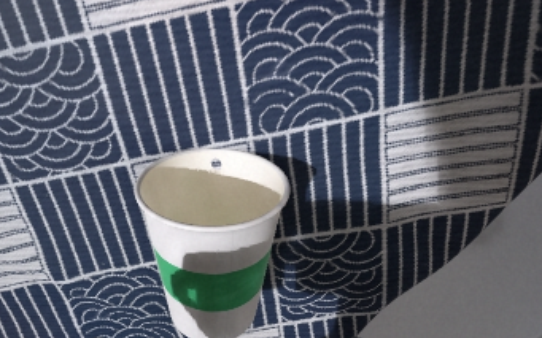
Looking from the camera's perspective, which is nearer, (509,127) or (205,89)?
(205,89)

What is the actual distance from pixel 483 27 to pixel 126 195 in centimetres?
22.5

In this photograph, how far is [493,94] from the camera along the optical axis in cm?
21.4

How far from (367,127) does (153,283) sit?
0.582 ft

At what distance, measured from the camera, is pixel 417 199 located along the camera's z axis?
0.235 metres

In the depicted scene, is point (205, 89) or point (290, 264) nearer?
point (205, 89)

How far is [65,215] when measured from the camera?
20.6 cm

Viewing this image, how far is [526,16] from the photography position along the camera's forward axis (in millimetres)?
199

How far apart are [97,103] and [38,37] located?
45mm

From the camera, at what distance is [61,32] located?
0.166 metres

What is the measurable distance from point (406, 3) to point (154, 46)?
5.26 inches

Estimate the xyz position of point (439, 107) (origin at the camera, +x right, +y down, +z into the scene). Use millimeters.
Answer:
(95, -36, 213)

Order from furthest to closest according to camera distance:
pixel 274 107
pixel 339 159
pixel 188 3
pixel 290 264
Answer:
pixel 290 264
pixel 339 159
pixel 274 107
pixel 188 3

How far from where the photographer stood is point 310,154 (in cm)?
21.4

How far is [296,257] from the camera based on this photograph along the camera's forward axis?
0.785 feet

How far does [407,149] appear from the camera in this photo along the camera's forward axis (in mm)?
221

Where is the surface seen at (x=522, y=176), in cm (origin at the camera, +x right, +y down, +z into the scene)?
(15.0, 0.5, 23.3)
